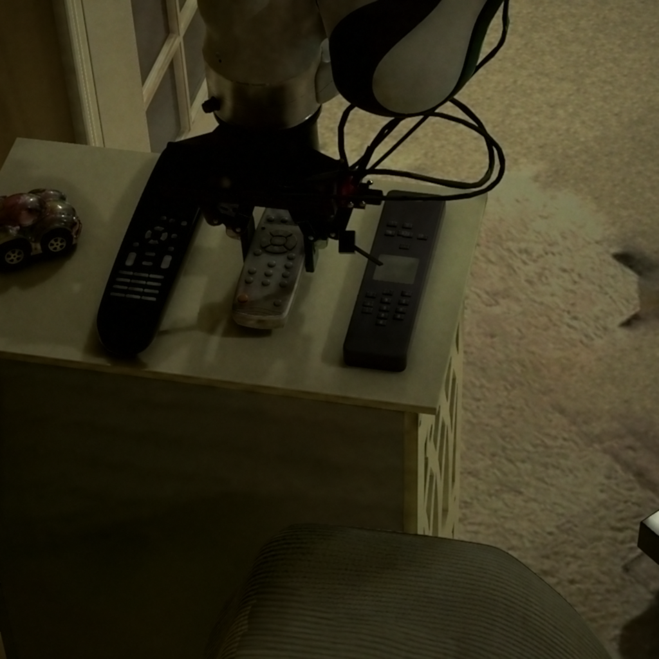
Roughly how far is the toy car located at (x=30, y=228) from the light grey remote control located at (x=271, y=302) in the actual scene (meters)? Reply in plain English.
The actual distance between the toy car located at (x=30, y=228) and the light grey remote control located at (x=271, y=302) is close to 0.22 metres.
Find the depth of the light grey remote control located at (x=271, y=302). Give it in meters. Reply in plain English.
The camera depth at the light grey remote control located at (x=271, y=302) is 1.57 metres.
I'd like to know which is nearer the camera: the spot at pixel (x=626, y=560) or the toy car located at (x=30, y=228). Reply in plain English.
Of the spot at pixel (x=626, y=560) and the toy car located at (x=30, y=228), the lower depth value goes to the toy car located at (x=30, y=228).
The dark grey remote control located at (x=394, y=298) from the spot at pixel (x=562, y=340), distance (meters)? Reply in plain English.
The actual distance between the dark grey remote control located at (x=394, y=298) and the spot at pixel (x=562, y=340) is close to 1.06 metres.
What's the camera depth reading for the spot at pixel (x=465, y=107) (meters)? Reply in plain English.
The spot at pixel (x=465, y=107) is at a depth of 1.49 metres.
